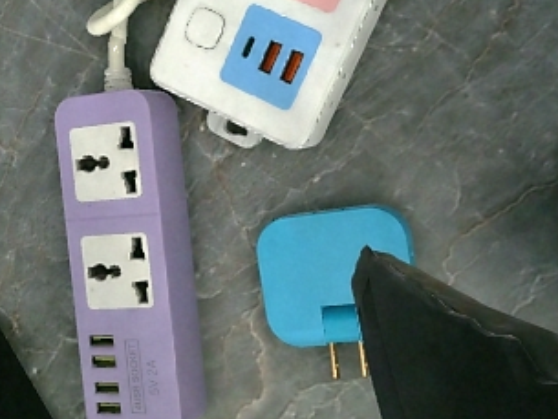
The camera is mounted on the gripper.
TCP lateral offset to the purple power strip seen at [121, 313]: 2 cm to the left
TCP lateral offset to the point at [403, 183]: 11 cm to the right
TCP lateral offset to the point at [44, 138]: 6 cm to the left
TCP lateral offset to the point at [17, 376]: 8 cm to the left
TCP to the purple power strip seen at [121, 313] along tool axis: 11 cm
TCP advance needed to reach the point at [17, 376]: 11 cm
